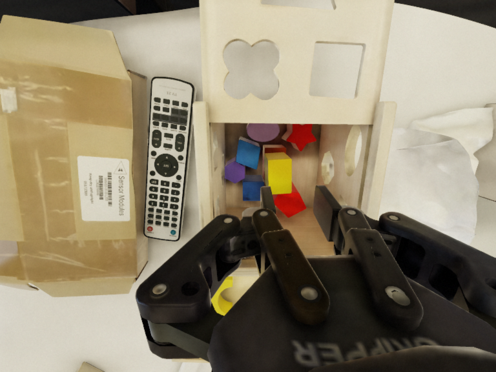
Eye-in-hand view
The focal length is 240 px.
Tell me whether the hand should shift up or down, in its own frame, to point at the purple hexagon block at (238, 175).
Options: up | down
down

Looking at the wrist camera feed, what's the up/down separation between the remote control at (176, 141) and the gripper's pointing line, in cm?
Up by 1.2 cm

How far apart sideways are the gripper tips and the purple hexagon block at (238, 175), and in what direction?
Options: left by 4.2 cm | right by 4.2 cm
left by 4.2 cm

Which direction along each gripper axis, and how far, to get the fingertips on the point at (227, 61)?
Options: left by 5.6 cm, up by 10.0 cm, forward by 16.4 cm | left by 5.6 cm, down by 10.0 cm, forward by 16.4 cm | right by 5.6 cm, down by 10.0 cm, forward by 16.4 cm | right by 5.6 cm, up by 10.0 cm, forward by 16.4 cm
left by 5.6 cm, up by 10.0 cm, forward by 16.4 cm

